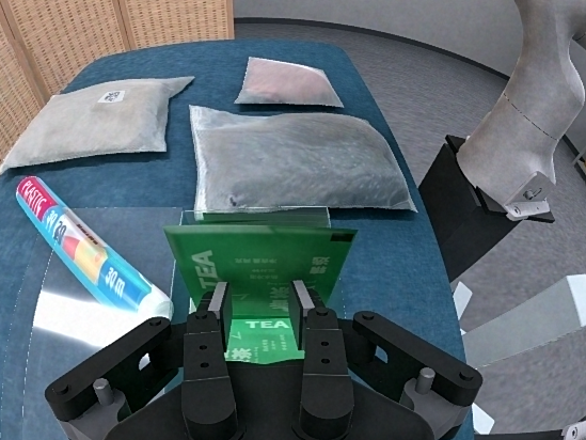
[INFO] planar end effector move to the beige bag at (89, 131) (centimetres): left by 23.9; up by 14.5
[INFO] three-part TCP move to the grey bag at (322, 155) (centimetres): right by 6.9; up by 8.9; forward by 16.1
[INFO] camera range to the beige bag at (89, 131) (centimetres): 32.7
